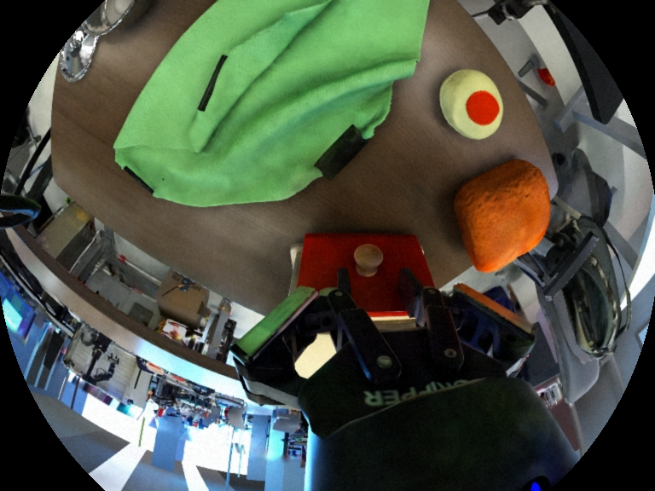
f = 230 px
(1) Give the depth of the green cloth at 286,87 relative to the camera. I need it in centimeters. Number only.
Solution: 14.2
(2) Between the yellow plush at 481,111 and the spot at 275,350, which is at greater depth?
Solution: yellow plush at 481,111
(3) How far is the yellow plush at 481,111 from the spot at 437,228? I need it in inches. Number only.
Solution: 5.3
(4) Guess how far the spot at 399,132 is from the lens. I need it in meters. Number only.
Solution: 0.165
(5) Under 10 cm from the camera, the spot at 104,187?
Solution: No
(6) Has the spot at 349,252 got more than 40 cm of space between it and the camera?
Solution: No
